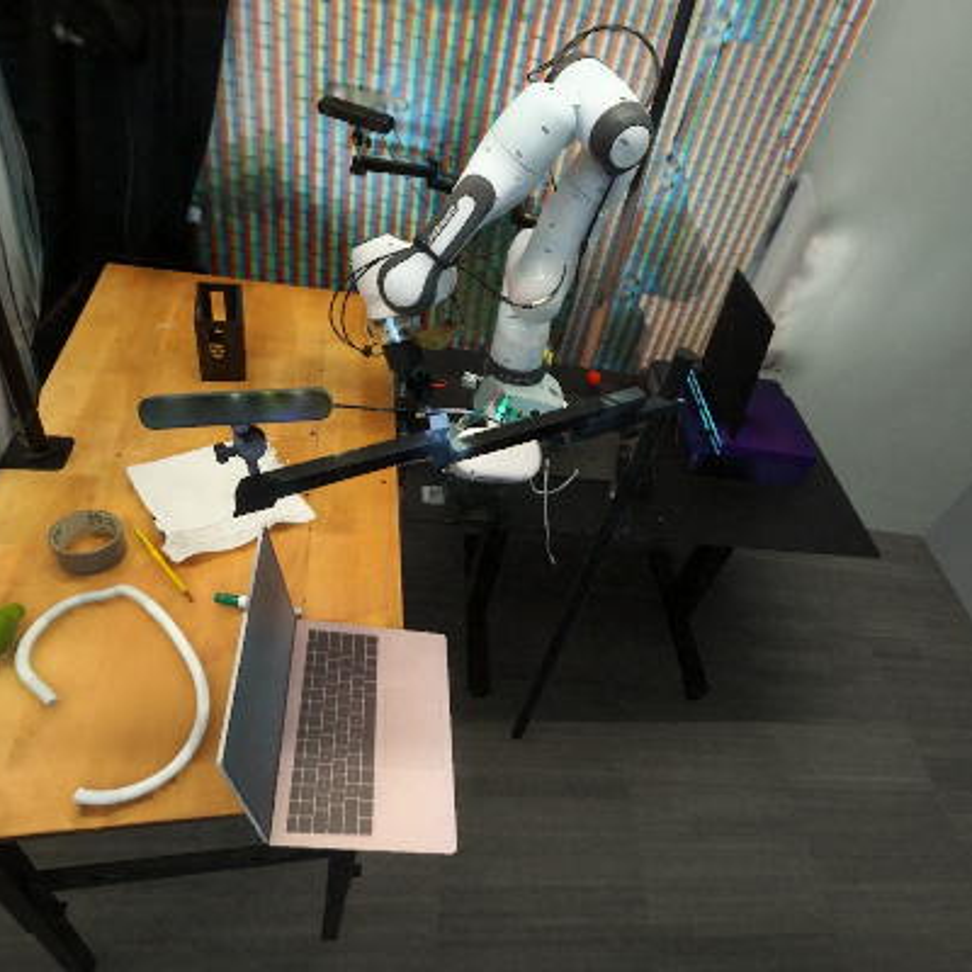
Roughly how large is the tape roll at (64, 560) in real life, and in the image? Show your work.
Physical size ≈ 9.9 cm
Edges: (77, 510), (98, 573)
Size in pixels = √((98 − 77)² + (573 − 510)²) = 66 px
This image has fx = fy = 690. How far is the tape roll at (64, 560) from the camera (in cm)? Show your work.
Depth = focal length × physical size ÷ size in pixels = 690 × 9.9 ÷ 66 = 103.5 cm
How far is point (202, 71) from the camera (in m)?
1.401
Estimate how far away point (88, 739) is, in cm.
82.4
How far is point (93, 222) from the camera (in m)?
1.570
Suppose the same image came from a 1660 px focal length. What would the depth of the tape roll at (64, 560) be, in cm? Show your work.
Depth = focal length × physical size ÷ size in pixels = 1660 × 9.9 ÷ 66 = 249.0 cm
